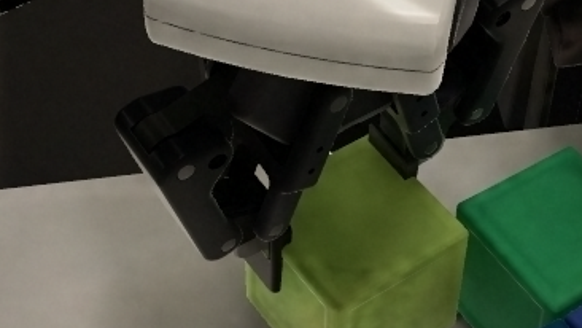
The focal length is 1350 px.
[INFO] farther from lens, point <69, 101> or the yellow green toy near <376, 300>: Point <69, 101>.
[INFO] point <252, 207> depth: 418 millimetres.
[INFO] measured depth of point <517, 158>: 552 millimetres.
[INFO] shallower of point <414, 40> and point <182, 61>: Point <414, 40>.
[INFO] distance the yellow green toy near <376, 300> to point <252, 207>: 52 millimetres.
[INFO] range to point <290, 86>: 376 millimetres.
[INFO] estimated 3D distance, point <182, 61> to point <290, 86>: 1105 millimetres.
